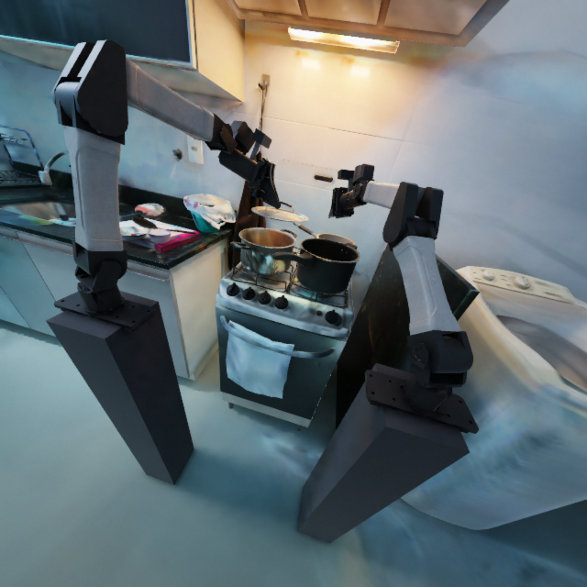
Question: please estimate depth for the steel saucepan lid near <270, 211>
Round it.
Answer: Looking through the camera, the steel saucepan lid near <270, 211> is about 64 cm away.

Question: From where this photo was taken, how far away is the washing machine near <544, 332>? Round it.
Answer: In this image, the depth of the washing machine near <544, 332> is roughly 67 cm.

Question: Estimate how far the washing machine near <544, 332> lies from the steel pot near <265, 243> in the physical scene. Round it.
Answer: distance from the steel pot near <265, 243> to the washing machine near <544, 332> is roughly 103 cm

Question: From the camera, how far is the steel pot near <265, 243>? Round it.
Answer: The distance between the lens and the steel pot near <265, 243> is 89 cm.

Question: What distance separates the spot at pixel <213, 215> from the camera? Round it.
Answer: Seen from the camera, the spot at pixel <213, 215> lies at a depth of 99 cm.

